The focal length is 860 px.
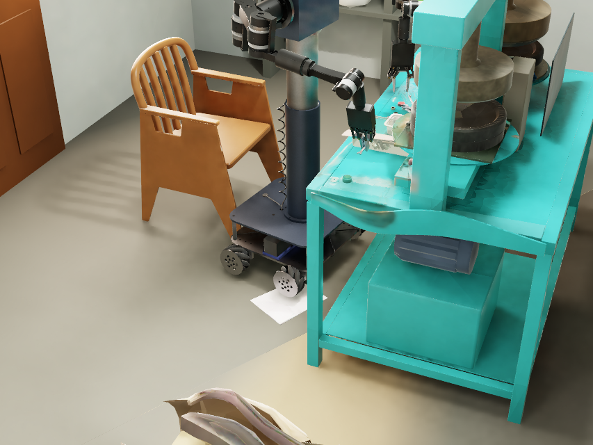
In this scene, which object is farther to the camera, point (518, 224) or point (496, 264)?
point (496, 264)

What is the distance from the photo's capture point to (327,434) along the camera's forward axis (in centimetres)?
329.0

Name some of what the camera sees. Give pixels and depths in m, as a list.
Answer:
- brown chair (231, 131): 4.457 m

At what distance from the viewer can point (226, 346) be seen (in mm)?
3716

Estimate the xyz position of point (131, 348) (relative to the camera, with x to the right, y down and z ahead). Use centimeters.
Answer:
(-71.5, 54.2, 371.5)

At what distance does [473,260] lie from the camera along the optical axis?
10.860 ft

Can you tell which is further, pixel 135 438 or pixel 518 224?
pixel 135 438

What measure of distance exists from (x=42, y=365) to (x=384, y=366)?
1.438m

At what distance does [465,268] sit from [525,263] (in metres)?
0.764

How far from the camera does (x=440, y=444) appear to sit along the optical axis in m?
3.240

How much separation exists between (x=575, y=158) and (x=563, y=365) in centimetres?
89.0

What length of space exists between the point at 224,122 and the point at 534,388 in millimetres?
2103

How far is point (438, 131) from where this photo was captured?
2767mm

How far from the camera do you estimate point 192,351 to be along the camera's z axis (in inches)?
145.38

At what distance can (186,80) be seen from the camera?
4.509m

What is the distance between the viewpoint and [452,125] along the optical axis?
276.0 cm

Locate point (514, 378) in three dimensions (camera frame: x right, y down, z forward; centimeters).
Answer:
(84.7, 60.5, 332.0)

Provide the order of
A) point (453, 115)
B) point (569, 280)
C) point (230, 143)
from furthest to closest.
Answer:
1. point (230, 143)
2. point (569, 280)
3. point (453, 115)
